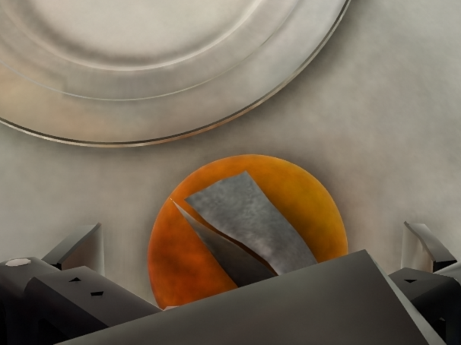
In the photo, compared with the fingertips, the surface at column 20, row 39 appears higher.
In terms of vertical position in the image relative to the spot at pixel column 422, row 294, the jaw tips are further up.
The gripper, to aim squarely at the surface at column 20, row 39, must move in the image up.
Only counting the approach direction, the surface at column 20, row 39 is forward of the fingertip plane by 0.016 metres.
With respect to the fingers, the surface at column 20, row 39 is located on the left.
